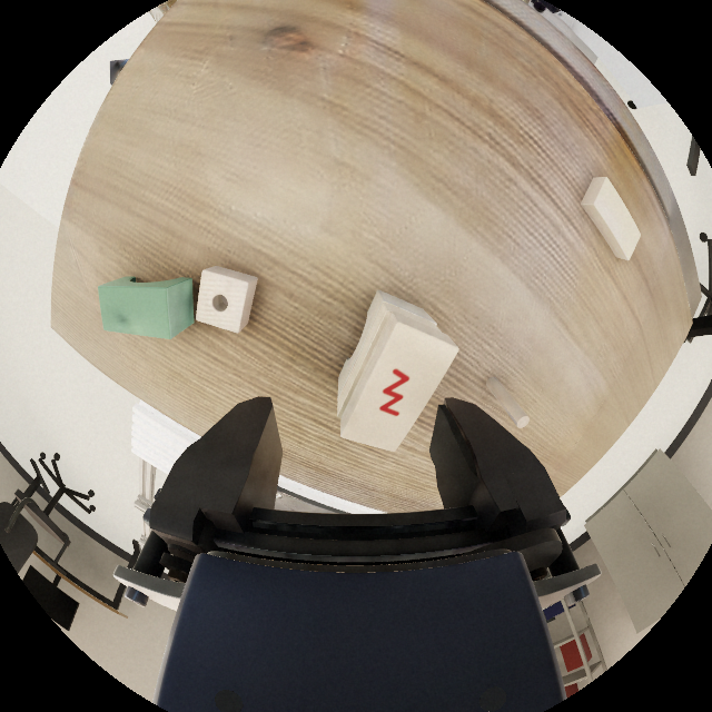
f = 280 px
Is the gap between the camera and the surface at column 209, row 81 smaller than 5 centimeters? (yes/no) No
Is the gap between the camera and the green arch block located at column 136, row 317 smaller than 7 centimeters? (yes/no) No
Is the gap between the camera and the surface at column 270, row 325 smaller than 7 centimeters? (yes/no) No
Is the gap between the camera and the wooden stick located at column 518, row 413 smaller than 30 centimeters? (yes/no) Yes
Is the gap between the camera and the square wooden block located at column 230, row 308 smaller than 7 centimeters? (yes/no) No
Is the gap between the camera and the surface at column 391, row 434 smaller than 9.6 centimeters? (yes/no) No
